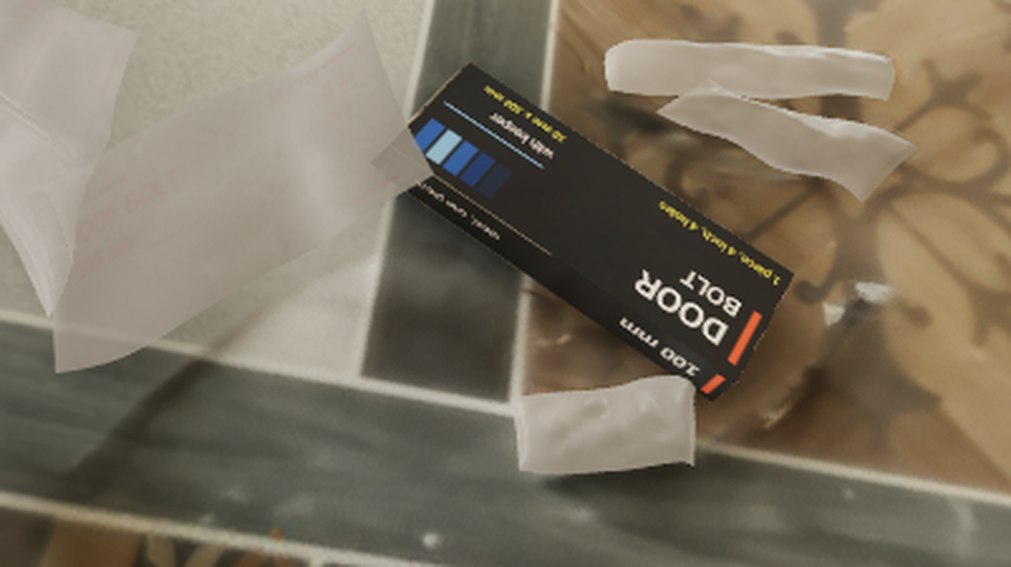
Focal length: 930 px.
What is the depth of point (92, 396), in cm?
26.5
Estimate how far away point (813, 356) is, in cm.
31.6
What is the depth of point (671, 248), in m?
0.304
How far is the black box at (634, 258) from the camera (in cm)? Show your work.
Real span ≈ 13.4 cm
Opposite edges: (416, 113), (758, 341)
Span in the image = √((758 − 416)² + (341 − 113)²) = 411 px
Depth = focal length × real span ÷ span in the image = 930 × 13.4 ÷ 411 = 30.3 cm
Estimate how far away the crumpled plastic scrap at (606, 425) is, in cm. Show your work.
Real span ≈ 5.5 cm
Opposite edges: (517, 432), (693, 419)
Span in the image = √((693 − 517)² + (432 − 419)²) = 176 px
Depth = focal length × real span ÷ span in the image = 930 × 5.5 ÷ 176 = 29.1 cm
